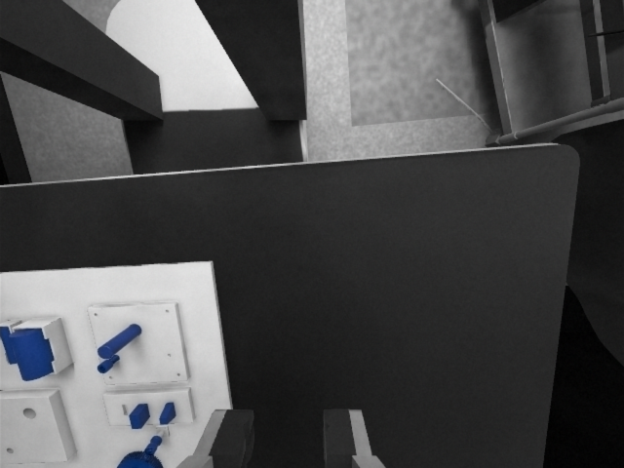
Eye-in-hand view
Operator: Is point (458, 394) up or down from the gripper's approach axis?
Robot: To aim directly at point (458, 394), the end effector must shift, in its own frame, down.
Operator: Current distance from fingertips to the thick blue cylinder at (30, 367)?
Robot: It measures 37.6 centimeters.
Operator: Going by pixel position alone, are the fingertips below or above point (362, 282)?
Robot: In the frame, the fingertips are below point (362, 282).
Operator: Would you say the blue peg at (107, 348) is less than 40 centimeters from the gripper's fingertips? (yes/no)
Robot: Yes
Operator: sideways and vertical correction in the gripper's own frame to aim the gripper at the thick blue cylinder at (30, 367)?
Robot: The gripper should go 32.4 centimeters to the left and 11.0 centimeters down.
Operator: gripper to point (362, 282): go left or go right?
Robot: Right.
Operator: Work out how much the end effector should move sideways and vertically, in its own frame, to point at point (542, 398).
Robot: To line the gripper up with point (542, 398) in its own frame, it should move 33.4 centimeters to the right and 19.0 centimeters down.
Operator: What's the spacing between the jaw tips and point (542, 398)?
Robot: Close to 42.9 centimeters.
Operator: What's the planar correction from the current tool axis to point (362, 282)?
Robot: To line the gripper up with point (362, 282) in its own frame, it should move 7.4 centimeters to the right and 1.8 centimeters down.
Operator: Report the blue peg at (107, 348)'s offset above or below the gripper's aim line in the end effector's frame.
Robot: The gripper's vertical error to the blue peg at (107, 348), expressed in its own frame, is 7.2 centimeters down.
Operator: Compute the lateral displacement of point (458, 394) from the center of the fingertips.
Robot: 21.6 centimeters to the right, roughly.
